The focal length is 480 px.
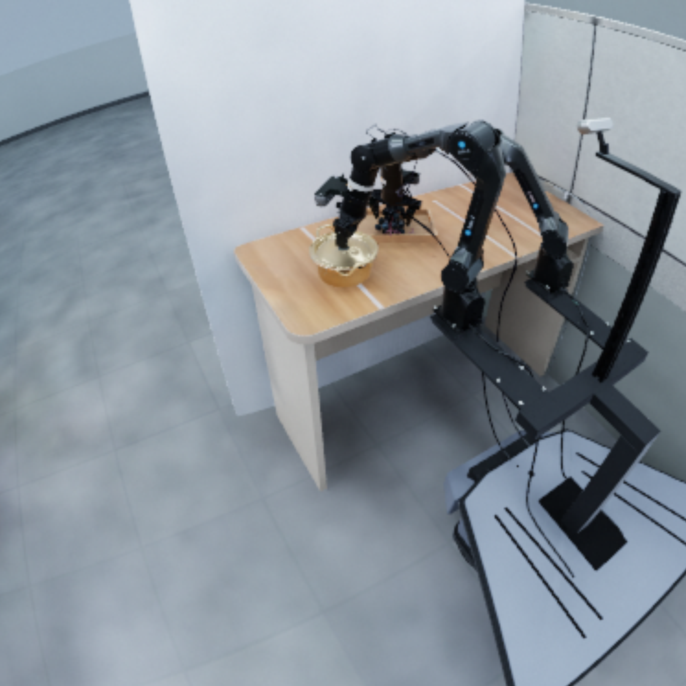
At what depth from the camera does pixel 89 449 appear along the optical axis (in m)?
1.679

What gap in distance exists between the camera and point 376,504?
152.8 cm

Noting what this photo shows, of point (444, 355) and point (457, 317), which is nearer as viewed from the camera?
point (457, 317)

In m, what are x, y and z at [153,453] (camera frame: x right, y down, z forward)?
(-0.710, 0.423, 1.678)

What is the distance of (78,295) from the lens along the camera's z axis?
2.437m

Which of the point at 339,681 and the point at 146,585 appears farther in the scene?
the point at 146,585

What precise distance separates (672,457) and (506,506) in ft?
2.508

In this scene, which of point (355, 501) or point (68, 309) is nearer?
point (355, 501)

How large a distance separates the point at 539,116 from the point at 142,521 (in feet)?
6.405

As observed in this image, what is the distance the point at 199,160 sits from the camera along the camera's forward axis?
1.106m

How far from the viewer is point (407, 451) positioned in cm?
167.9

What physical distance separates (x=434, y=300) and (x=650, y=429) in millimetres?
1058

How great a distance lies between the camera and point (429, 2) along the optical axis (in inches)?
43.08

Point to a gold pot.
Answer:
[361, 269]

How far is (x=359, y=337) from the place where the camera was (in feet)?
5.601

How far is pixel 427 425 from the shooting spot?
175.9 centimetres

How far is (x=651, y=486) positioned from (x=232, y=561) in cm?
130.5

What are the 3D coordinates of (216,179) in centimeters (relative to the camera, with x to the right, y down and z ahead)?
(-32.6, -42.6, 116.2)
